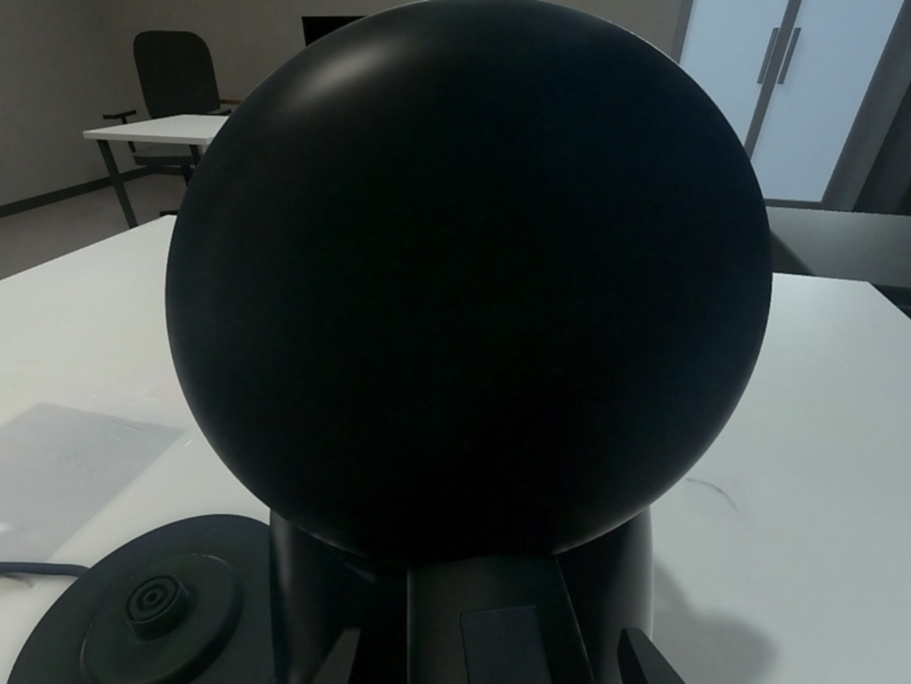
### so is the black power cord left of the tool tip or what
Yep.

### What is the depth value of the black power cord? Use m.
0.313m.

